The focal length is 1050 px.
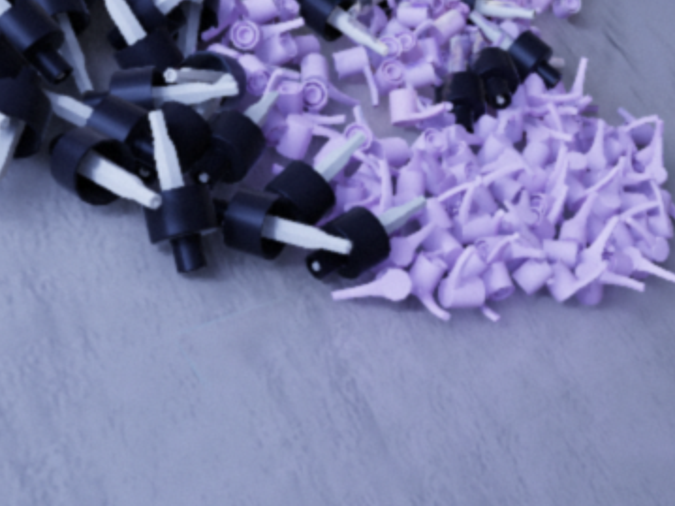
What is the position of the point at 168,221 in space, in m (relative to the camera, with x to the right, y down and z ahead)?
(-0.072, -0.014, 0.453)

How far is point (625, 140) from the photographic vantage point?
0.697 m

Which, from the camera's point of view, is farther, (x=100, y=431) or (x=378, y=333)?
(x=378, y=333)

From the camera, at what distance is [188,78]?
1.643 ft

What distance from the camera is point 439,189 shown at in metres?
0.571

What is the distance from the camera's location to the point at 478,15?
673 millimetres

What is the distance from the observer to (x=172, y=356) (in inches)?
17.34

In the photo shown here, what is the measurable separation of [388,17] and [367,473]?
324 mm

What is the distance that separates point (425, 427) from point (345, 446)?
0.150 feet

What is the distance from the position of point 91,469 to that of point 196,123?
169mm

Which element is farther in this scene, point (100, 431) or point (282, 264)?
point (282, 264)

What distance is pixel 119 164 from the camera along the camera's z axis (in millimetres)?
472

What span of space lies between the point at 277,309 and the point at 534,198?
0.202 metres

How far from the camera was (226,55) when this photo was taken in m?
0.535

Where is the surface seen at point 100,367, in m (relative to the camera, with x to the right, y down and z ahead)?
(-0.093, 0.045, 0.421)

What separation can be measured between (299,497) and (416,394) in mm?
87

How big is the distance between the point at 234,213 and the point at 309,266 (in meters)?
0.048

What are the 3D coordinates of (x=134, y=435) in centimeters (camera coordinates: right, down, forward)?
(-7.7, 6.9, 41.0)

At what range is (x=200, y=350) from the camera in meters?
0.449

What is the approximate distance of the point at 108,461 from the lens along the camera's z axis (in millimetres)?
398
